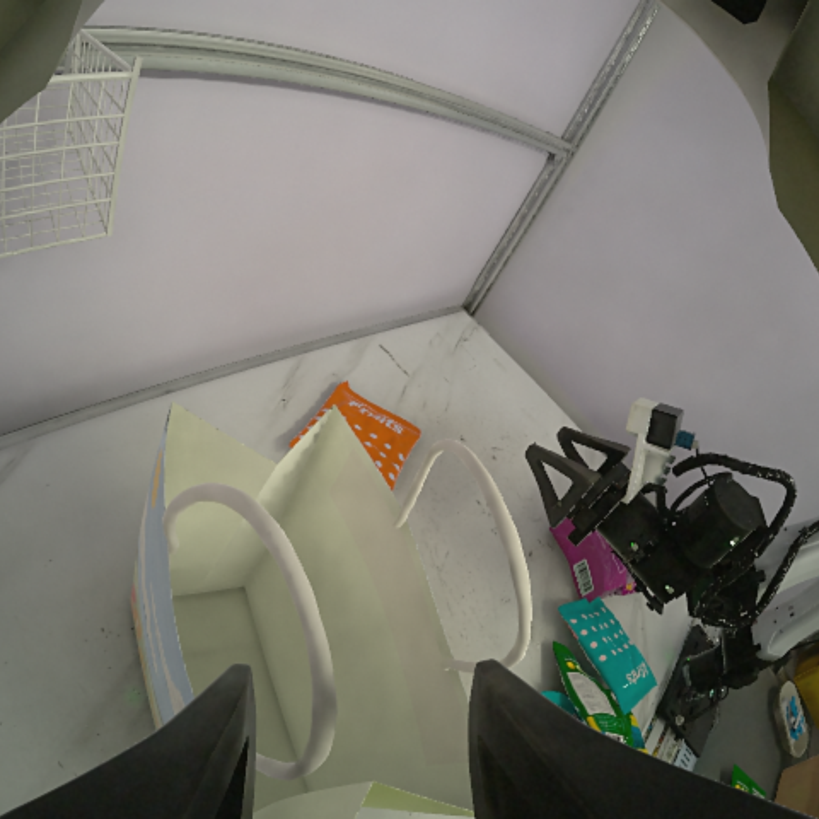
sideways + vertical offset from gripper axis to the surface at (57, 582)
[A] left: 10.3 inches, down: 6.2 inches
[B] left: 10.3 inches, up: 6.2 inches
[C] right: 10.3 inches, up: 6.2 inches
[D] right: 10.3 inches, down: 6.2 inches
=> A
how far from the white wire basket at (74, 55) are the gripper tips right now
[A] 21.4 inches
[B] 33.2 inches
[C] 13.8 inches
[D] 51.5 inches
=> C
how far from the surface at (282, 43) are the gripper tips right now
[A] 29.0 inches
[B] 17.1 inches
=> B
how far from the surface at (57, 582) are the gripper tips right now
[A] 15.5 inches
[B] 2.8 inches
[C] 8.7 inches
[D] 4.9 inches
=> A
